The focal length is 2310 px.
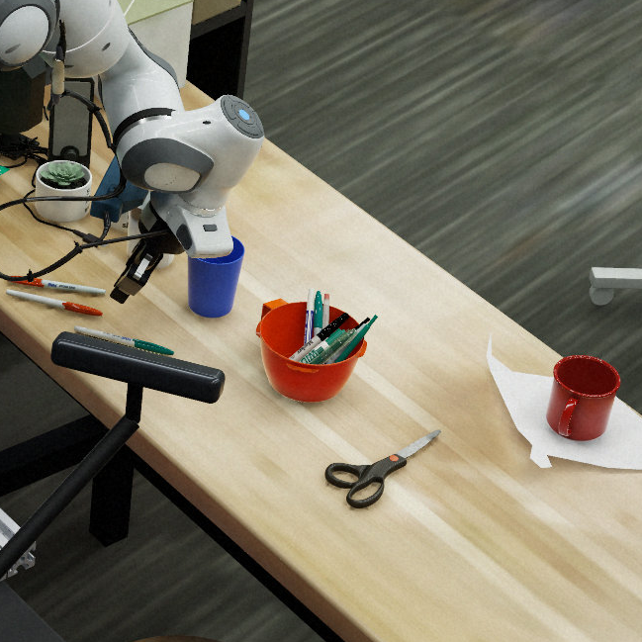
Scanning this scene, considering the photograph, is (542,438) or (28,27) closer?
(28,27)

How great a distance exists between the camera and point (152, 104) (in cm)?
284.3

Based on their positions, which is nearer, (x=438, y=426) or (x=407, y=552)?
(x=407, y=552)

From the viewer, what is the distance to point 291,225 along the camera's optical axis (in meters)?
3.337

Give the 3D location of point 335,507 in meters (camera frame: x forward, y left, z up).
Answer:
(2.846, -0.018, -0.230)

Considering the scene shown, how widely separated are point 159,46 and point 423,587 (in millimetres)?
1128

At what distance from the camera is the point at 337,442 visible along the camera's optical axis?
116.11 inches

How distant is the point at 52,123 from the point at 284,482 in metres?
0.720

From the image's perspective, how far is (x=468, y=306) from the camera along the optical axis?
127.00 inches

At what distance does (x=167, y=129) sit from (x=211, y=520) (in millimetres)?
485

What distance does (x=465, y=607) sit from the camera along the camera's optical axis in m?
2.727

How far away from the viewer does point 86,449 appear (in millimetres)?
3963

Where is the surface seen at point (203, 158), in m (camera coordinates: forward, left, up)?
(2.842, 0.144, 0.199)

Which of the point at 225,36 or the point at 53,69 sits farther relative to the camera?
the point at 225,36

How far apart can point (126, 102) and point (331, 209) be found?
59.7 cm

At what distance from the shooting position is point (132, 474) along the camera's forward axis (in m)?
4.085

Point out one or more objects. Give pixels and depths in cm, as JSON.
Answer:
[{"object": "black cables", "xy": [31, 153], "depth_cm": 338.0}, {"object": "white paper", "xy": [615, 446], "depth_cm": 300.5}, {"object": "black scissors", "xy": [374, 473], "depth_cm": 288.8}, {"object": "orange container", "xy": [281, 339], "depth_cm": 306.0}, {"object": "dark red mug", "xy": [574, 397], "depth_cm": 295.9}]

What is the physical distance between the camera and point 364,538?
9.206 ft
